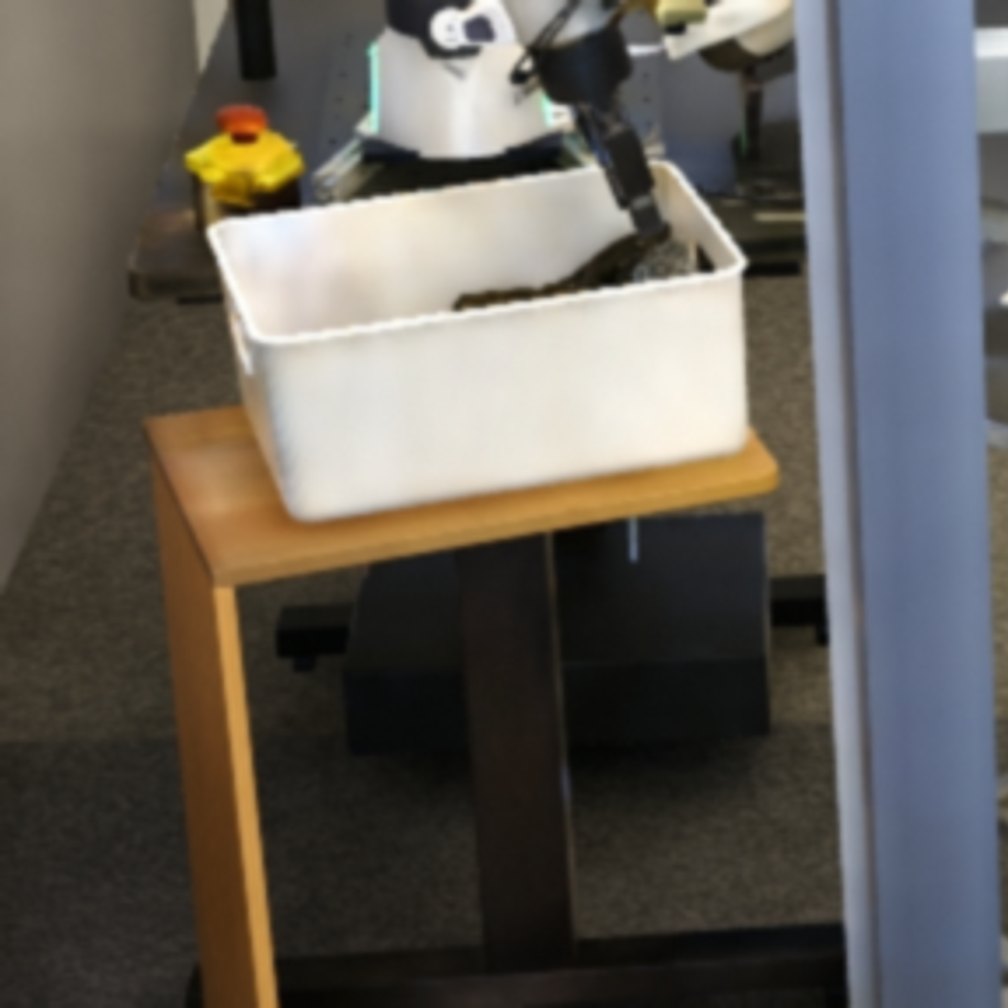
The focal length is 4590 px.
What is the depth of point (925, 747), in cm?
296.6
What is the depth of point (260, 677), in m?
4.88
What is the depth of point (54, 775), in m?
4.67
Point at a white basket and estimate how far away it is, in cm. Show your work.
Location: (481, 383)
Opposite edges: (238, 375), (741, 296)
Apparent span = √((741 − 238)² + (375 − 296)²) = 509 px
True span ≈ 39.0 cm
Distance from the camera = focal length × true span ÷ apparent span = 4590 × 39.0 ÷ 509 = 351.7 cm
